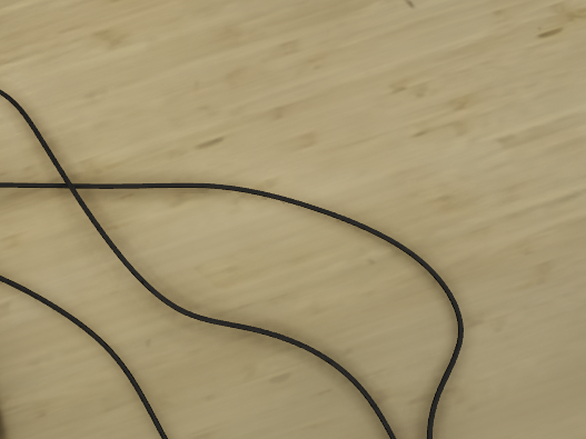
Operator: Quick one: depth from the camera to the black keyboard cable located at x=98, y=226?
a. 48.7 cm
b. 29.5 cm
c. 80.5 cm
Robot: a
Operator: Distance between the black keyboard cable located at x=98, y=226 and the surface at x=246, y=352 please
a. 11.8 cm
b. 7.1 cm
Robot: a
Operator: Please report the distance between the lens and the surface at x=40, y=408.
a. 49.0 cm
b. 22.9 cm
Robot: a
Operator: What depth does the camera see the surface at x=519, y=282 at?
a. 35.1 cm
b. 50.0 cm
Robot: b
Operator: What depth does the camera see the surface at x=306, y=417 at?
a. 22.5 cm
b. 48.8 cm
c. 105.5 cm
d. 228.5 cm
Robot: b
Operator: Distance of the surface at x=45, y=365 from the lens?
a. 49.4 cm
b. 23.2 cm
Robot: a
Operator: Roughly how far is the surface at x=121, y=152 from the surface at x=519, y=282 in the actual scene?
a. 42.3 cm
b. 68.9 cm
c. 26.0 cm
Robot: c
